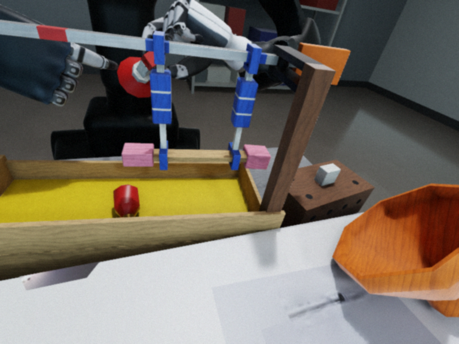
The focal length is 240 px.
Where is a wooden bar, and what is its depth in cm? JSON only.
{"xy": [139, 150], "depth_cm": 24.2}
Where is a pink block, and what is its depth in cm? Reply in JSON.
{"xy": [262, 156], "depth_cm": 26.9}
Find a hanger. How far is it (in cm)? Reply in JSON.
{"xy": [245, 108], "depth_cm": 23.1}
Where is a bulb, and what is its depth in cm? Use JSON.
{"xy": [124, 202], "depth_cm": 27.6}
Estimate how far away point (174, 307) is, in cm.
17.3
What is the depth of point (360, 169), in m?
1.838
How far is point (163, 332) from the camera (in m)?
0.160
